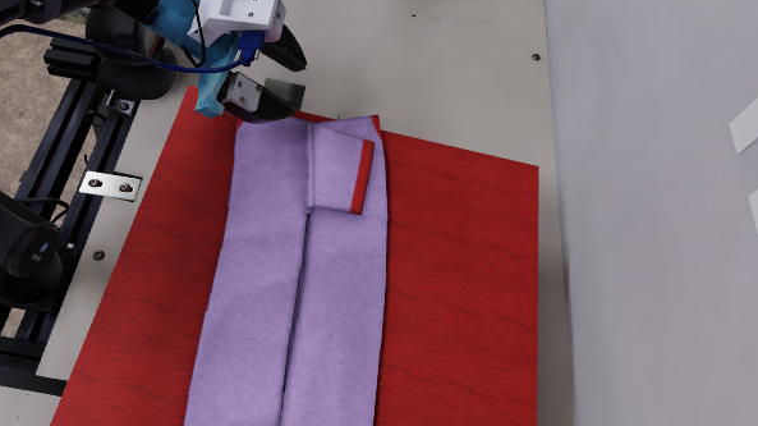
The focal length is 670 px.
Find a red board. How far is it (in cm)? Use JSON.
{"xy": [478, 355], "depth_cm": 68.0}
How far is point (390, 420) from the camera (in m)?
0.64
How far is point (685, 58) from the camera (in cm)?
66.2
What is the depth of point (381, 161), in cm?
78.6
